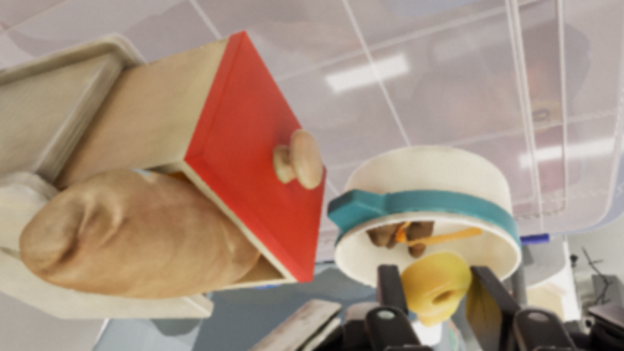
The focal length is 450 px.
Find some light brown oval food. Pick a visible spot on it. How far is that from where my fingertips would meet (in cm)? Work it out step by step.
Where the fingertips would meet: pixel (431, 290), depth ≈ 17.2 cm
Light brown oval food: pixel (187, 234), depth ≈ 18.4 cm
Forward = object depth - fingertip depth = 18.4 - 17.2 = 1.2 cm
Right of the fingertips ≈ -9.8 cm
Down from the fingertips ≈ -2.1 cm
Straight-line distance = √(forward² + right² + down²) = √(1.2² + (-9.8)² + (-2.1)²) = 10.1 cm
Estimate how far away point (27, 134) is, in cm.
23.0
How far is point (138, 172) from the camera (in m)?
0.18
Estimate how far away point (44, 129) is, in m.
0.23
